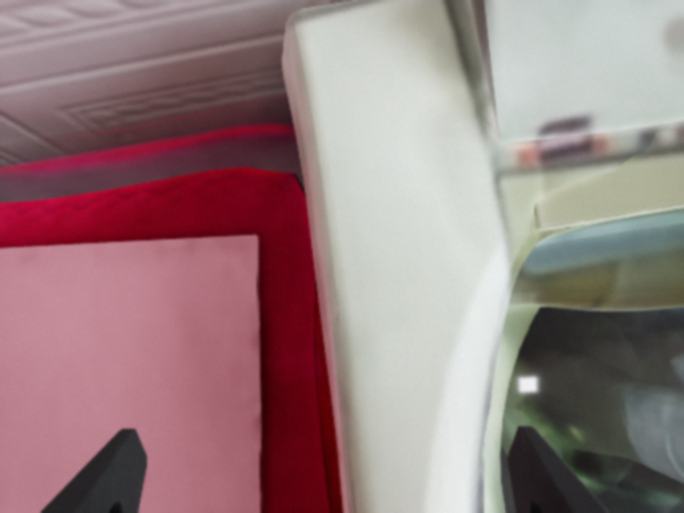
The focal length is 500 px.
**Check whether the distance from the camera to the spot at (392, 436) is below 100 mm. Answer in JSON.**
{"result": false}

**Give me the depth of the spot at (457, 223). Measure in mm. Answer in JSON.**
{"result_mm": 222}

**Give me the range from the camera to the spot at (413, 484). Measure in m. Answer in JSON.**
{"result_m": 0.209}

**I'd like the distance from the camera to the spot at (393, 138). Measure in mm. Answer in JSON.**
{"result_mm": 230}

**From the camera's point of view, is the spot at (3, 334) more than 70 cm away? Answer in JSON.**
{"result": false}

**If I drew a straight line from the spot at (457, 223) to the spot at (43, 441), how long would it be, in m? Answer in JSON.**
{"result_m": 0.300}

